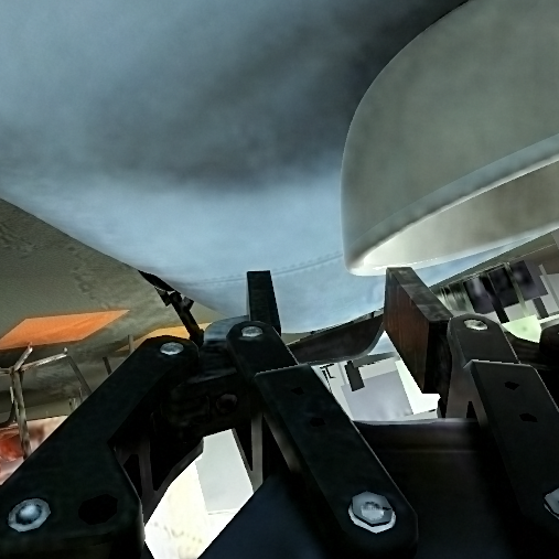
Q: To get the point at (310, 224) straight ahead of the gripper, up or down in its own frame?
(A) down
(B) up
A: A
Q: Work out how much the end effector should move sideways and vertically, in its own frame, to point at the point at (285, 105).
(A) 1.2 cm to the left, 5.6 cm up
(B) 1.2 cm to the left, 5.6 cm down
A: A
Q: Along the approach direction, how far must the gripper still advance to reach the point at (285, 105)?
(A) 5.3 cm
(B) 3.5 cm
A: B
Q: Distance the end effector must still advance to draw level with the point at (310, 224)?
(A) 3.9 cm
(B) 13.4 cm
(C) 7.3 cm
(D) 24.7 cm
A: B
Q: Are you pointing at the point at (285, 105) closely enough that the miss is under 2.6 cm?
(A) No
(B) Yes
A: A
